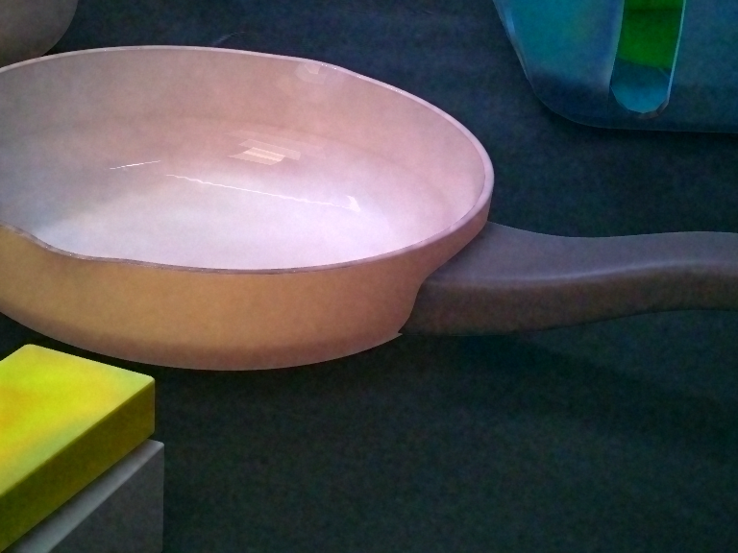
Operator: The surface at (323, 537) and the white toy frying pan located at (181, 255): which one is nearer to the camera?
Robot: The surface at (323, 537)
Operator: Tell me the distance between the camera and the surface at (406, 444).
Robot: 0.460 m
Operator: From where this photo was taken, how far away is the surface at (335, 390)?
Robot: 0.478 m
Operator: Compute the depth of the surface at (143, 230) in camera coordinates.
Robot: 0.530 m
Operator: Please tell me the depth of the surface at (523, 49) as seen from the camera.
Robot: 0.614 m
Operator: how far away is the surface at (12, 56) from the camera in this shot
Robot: 0.617 m
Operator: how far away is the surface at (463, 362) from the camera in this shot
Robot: 0.492 m
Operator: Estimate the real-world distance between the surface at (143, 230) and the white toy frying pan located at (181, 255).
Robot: 0.014 m
